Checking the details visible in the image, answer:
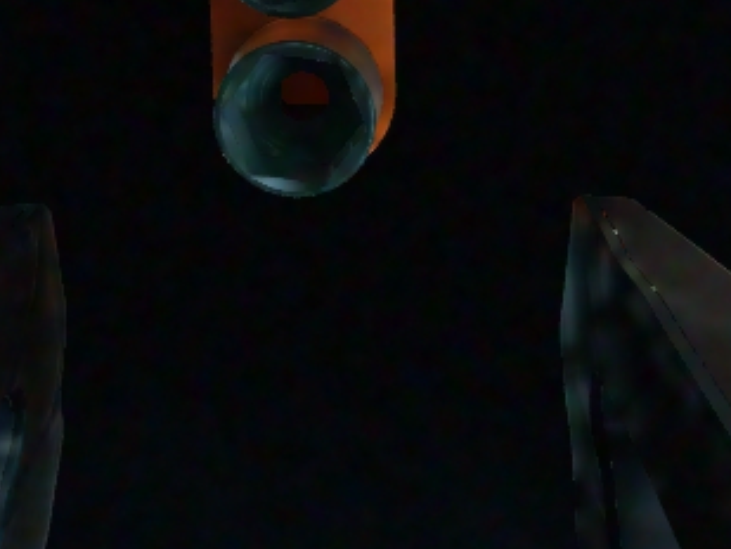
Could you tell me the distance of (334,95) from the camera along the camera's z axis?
0.136 meters

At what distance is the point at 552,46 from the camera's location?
0.505ft

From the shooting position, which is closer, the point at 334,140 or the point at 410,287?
the point at 334,140

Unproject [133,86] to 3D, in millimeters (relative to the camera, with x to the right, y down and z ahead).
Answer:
(-27, -22, 157)

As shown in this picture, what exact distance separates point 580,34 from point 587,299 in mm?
62

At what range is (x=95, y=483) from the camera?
0.584 ft

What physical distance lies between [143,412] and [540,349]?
51 mm

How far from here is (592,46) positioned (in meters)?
0.154

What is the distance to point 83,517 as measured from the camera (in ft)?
0.591

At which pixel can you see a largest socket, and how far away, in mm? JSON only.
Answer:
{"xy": [322, 48], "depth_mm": 125}

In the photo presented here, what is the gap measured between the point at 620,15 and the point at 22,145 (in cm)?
7.2

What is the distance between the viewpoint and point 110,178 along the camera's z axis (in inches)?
6.35

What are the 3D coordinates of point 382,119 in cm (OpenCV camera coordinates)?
(0.2, -1.6, 13.8)

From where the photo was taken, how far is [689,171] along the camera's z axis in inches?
6.29

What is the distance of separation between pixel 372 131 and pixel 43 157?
0.051 m

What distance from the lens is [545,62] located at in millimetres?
155
